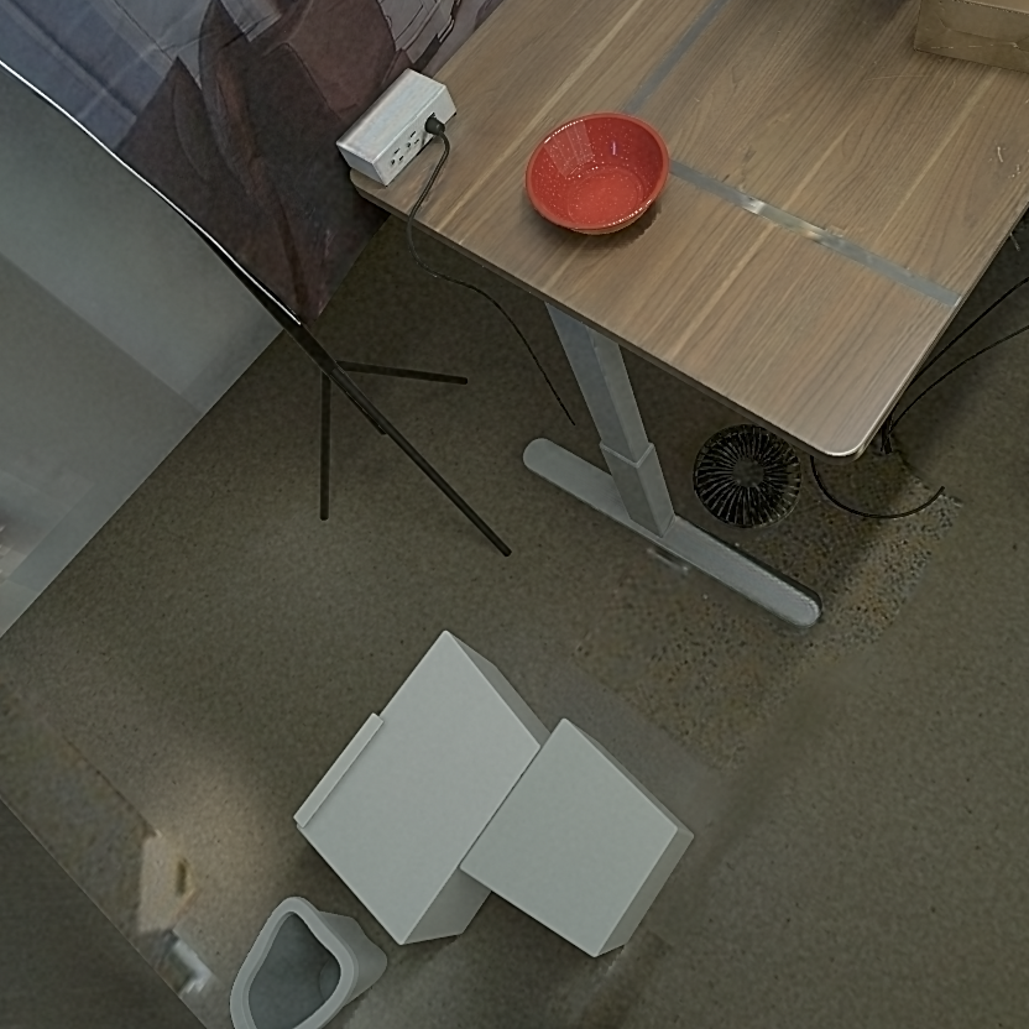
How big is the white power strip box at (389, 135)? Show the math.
Actual span ≈ 14.9 cm
Edge pixels: (357, 170), (438, 82)
Span in pixels = √((438 − 357)² + (170 − 82)²) = 120 px
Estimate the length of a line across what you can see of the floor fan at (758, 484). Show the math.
Actual span ≈ 20.7 cm
Edge pixels: (698, 450), (795, 505)
Span in pixels = √((795 − 698)² + (505 − 450)²) = 112 px
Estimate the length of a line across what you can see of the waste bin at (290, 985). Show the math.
Actual span ≈ 17.6 cm
Edge pixels: (250, 949), (347, 1003)
Span in pixels = √((347 − 250)² + (1003 − 949)²) = 111 px
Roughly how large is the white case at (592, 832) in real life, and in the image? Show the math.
Actual span ≈ 24.0 cm
Edge pixels: (533, 917), (633, 775)
Span in pixels = √((633 − 533)² + (917 − 775)²) = 174 px
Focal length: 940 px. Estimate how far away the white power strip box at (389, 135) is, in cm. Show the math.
Depth = focal length × actual span ÷ span in pixels = 940 × 14.9 ÷ 120 = 116.7 cm
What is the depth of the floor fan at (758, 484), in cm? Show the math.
Depth = focal length × actual span ÷ span in pixels = 940 × 20.7 ÷ 112 = 173.7 cm
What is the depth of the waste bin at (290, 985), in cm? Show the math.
Depth = focal length × actual span ÷ span in pixels = 940 × 17.6 ÷ 111 = 149.0 cm
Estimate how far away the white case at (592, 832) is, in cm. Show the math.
Depth = focal length × actual span ÷ span in pixels = 940 × 24.0 ÷ 174 = 129.7 cm
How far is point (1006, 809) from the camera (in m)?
1.54
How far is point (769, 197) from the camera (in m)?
1.08
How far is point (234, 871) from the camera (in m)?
1.72
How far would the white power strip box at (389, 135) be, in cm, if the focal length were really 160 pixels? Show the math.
Depth = focal length × actual span ÷ span in pixels = 160 × 14.9 ÷ 120 = 19.9 cm
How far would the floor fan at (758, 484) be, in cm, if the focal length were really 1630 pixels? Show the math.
Depth = focal length × actual span ÷ span in pixels = 1630 × 20.7 ÷ 112 = 301.3 cm
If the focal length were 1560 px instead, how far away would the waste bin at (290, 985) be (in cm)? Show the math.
Depth = focal length × actual span ÷ span in pixels = 1560 × 17.6 ÷ 111 = 247.4 cm
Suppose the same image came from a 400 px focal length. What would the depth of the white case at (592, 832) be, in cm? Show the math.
Depth = focal length × actual span ÷ span in pixels = 400 × 24.0 ÷ 174 = 55.2 cm
